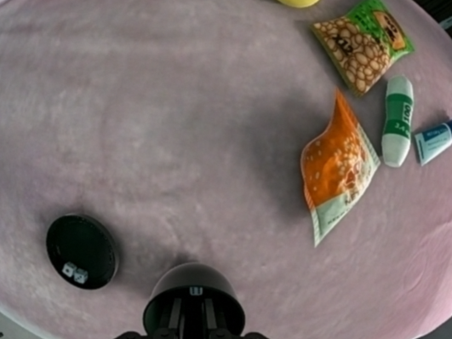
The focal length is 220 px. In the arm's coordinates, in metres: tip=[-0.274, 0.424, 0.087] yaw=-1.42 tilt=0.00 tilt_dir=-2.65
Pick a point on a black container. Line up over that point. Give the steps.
Black container: at (77, 248)
Going straight down, the gripper lands at: (193, 275)
Error right in the image ≈ -0.122 m
Error up in the image ≈ 0.021 m
Image right, in the arm's axes = (cos(yaw), sin(yaw)) = (cos(-1.42), sin(-1.42)) = (0.150, -0.989)
Image up, in the arm's axes = (-sin(yaw), cos(yaw)) = (0.989, 0.150)
Move = error right × image right + error up × image up = -0.122 × (0.150, -0.989) + 0.021 × (0.989, 0.150) = (0.002, 0.124) m
Goal = tip + move = (-0.274, 0.424) + (0.002, 0.124) = (-0.272, 0.548) m
Distance to move = √(0.002² + 0.124²) = 0.124 m
Lined up already (within 0.02 m)? 0.124 ≥ 0.02, so no
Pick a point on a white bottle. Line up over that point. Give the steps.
White bottle: at (398, 145)
Going straight down, the gripper lands at: (193, 275)
Error right in the image ≈ 0.225 m
Error up in the image ≈ 0.129 m
Image right, in the arm's axes = (cos(yaw), sin(yaw)) = (cos(-1.42), sin(-1.42)) = (0.150, -0.989)
Image up, in the arm's axes = (-sin(yaw), cos(yaw)) = (0.989, 0.150)
Move = error right × image right + error up × image up = 0.225 × (0.150, -0.989) + 0.129 × (0.989, 0.150) = (0.161, -0.203) m
Goal = tip + move = (-0.274, 0.424) + (0.161, -0.203) = (-0.113, 0.221) m
Distance to move = √(0.161² + (-0.203)²) = 0.259 m
Lined up already (within 0.02 m)? 0.259 ≥ 0.02, so no
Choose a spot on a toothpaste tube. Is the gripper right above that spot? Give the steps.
Toothpaste tube: at (435, 141)
Going straight down, the gripper lands at: (193, 275)
Error right in the image ≈ 0.361 m
Error up in the image ≈ 0.140 m
Image right, in the arm's axes = (cos(yaw), sin(yaw)) = (cos(-1.42), sin(-1.42)) = (0.150, -0.989)
Image up, in the arm's axes = (-sin(yaw), cos(yaw)) = (0.989, 0.150)
Move = error right × image right + error up × image up = 0.361 × (0.150, -0.989) + 0.140 × (0.989, 0.150) = (0.193, -0.336) m
Goal = tip + move = (-0.274, 0.424) + (0.193, -0.336) = (-0.081, 0.088) m
Distance to move = √(0.193² + (-0.336)²) = 0.387 m
Lined up (within 0.02 m)? 0.387 ≥ 0.02, so no
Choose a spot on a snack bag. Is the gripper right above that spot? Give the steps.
Snack bag: at (363, 32)
Going straight down, the gripper lands at: (193, 275)
Error right in the image ≈ 0.203 m
Error up in the image ≈ 0.265 m
Image right, in the arm's axes = (cos(yaw), sin(yaw)) = (cos(-1.42), sin(-1.42)) = (0.150, -0.989)
Image up, in the arm's axes = (-sin(yaw), cos(yaw)) = (0.989, 0.150)
Move = error right × image right + error up × image up = 0.203 × (0.150, -0.989) + 0.265 × (0.989, 0.150) = (0.293, -0.161) m
Goal = tip + move = (-0.274, 0.424) + (0.293, -0.161) = (0.019, 0.263) m
Distance to move = √(0.293² + (-0.161)²) = 0.334 m
Lined up (within 0.02 m)? 0.334 ≥ 0.02, so no
